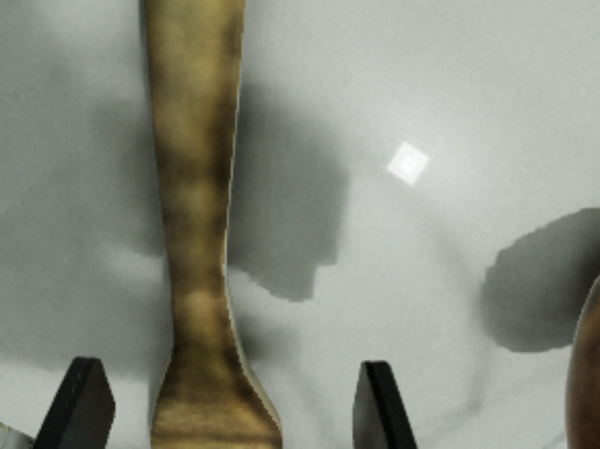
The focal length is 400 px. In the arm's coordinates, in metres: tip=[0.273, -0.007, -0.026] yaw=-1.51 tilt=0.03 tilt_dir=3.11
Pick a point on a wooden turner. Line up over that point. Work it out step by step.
Wooden turner: at (201, 77)
Where the gripper would land: (236, 303)
Offset right in the picture ≈ -0.005 m
Offset up in the picture ≈ 0.067 m
Picture right, in the arm's axes = (cos(yaw), sin(yaw)) = (cos(-1.51), sin(-1.51)) = (0.061, -0.998)
Picture up, in the arm's axes = (-sin(yaw), cos(yaw)) = (0.998, 0.061)
Move = offset right · picture right + offset up · picture up = -0.005 · (0.061, -0.998) + 0.067 · (0.998, 0.061) = (0.067, 0.009) m
Target = tip + move = (0.273, -0.007) + (0.067, 0.009) = (0.340, 0.002) m
Distance to move = √(0.067² + 0.009²) = 0.068 m
Lined up before moving (within 0.02 m)? 0.068 ≥ 0.02, so no
